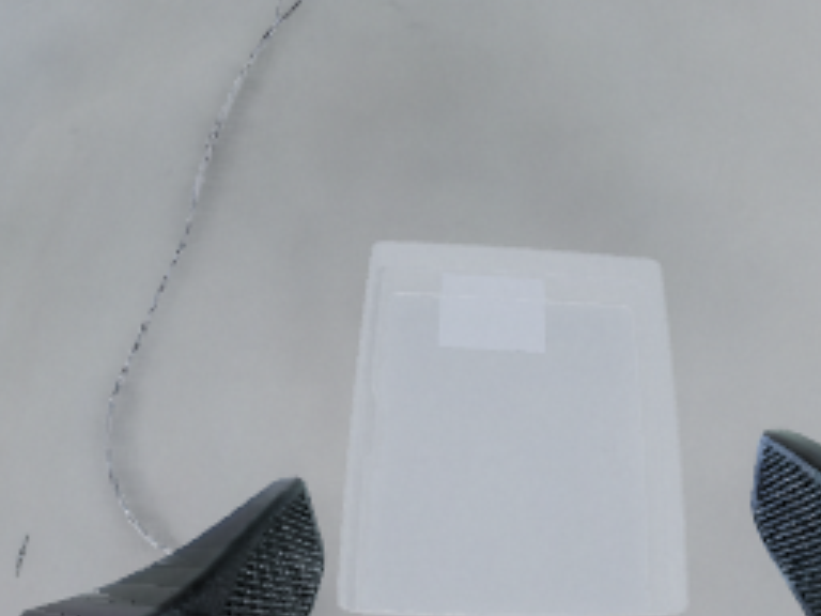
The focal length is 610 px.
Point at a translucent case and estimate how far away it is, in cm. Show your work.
Pixel: (556, 418)
Edge pixels: (349, 427), (675, 438)
Span in pixels = sqrt((675 - 349)**2 + (438 - 427)**2) = 326 px
Actual span ~ 8.9 cm
Distance = focal length * actual span / span in pixels = 610 * 8.9 / 326 = 16.7 cm
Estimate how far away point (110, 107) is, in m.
0.242
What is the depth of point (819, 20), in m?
0.324
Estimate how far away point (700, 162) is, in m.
0.254
